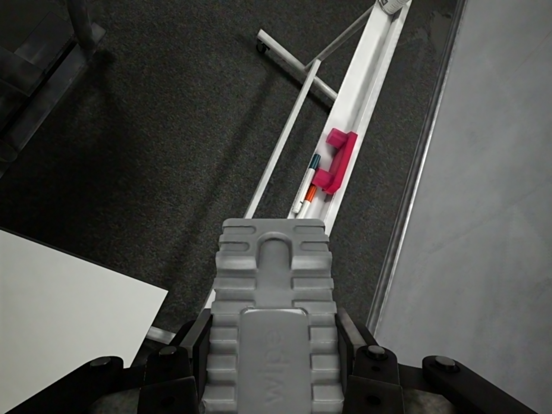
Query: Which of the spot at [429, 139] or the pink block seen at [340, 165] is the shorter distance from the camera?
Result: the spot at [429, 139]
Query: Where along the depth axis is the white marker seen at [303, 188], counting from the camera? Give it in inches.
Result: 22.6 inches
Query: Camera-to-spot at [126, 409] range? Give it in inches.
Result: 3.2 inches
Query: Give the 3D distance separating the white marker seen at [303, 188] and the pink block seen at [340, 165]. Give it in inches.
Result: 3.5 inches
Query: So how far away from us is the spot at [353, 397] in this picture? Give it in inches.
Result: 2.5 inches
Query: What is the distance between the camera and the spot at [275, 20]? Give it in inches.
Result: 55.0 inches
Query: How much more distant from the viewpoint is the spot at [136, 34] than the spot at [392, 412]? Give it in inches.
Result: 40.1 inches
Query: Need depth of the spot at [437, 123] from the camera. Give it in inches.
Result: 17.6 inches
